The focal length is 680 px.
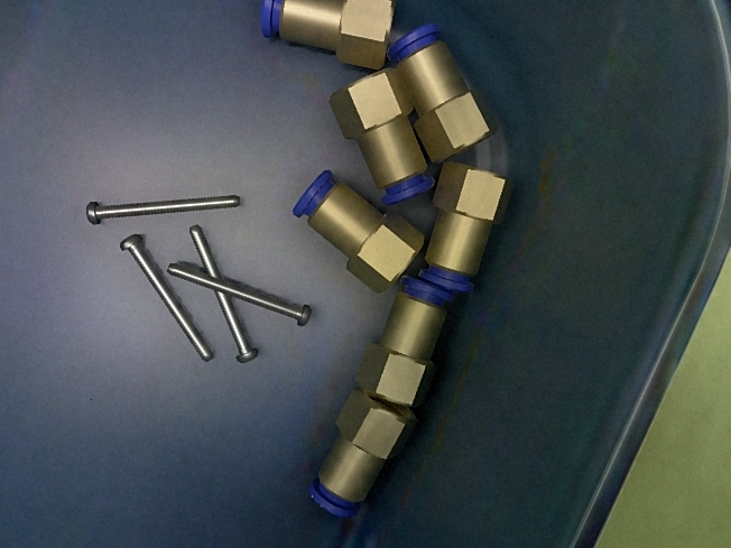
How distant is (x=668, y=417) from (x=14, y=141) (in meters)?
0.168

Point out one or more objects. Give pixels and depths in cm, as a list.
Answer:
- pipe connector [318,8]: 14.0 cm
- thin silver screw [175,269]: 14.9 cm

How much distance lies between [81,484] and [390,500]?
0.072 m

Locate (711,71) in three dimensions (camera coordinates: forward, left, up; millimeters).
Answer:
(96, -49, 29)

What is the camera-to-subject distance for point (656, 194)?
4.29 inches

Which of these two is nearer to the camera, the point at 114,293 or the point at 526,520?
the point at 526,520

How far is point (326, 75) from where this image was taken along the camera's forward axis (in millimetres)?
154

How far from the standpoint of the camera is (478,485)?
128 millimetres

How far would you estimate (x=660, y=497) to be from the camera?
0.173m

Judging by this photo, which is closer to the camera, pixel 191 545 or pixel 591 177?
pixel 591 177

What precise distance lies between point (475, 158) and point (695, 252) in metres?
0.070

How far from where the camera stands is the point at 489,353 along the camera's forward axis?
144mm

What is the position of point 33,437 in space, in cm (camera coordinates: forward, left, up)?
(15.7, 7.6, -3.7)

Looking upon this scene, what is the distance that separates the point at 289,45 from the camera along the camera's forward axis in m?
0.153

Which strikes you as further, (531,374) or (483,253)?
(483,253)

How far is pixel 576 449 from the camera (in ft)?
0.344

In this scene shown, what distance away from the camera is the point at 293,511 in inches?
6.42

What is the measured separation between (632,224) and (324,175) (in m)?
0.064
